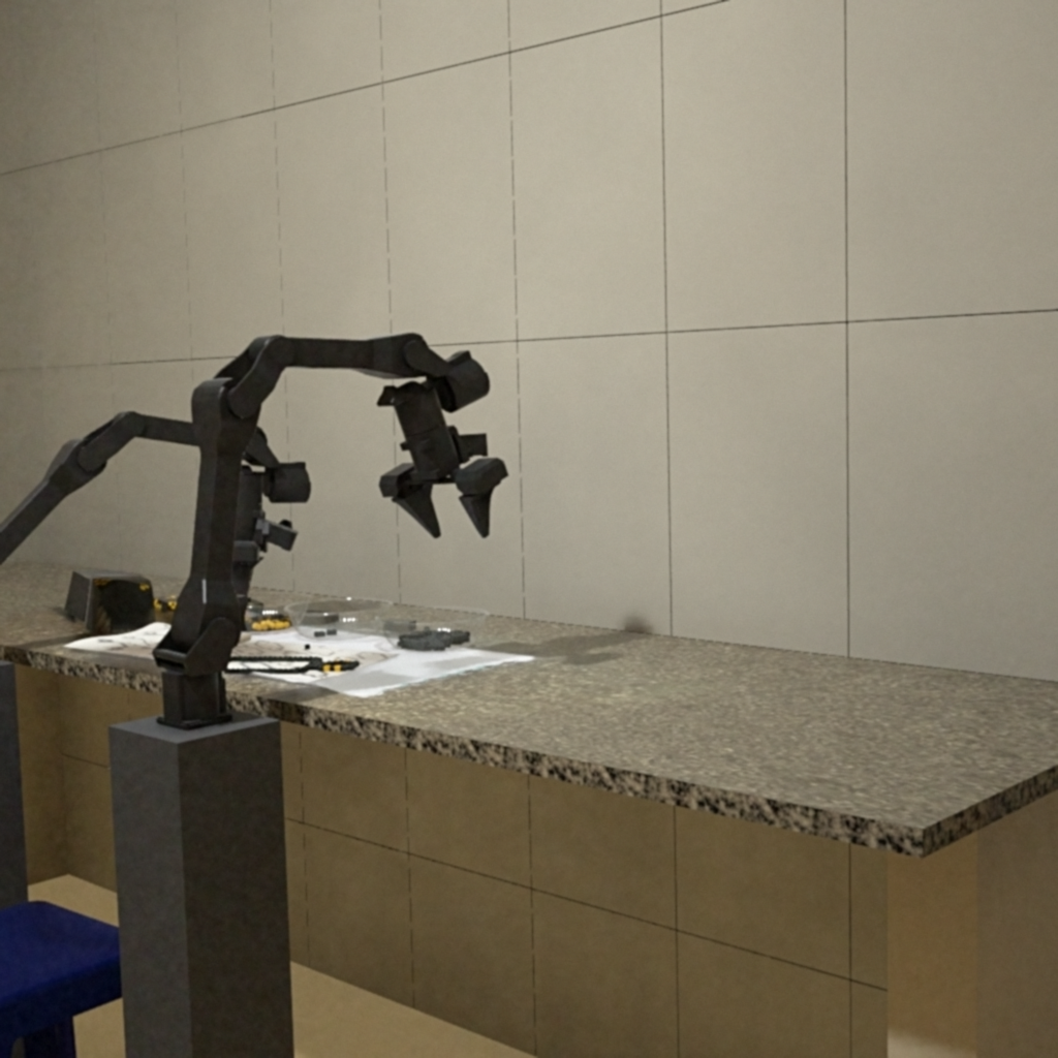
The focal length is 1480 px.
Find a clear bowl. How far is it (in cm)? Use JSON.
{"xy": [469, 621], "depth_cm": 209.6}
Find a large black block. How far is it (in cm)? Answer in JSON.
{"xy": [126, 598], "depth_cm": 235.6}
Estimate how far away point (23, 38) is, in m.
3.312
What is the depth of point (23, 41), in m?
3.313
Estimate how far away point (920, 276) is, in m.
1.880
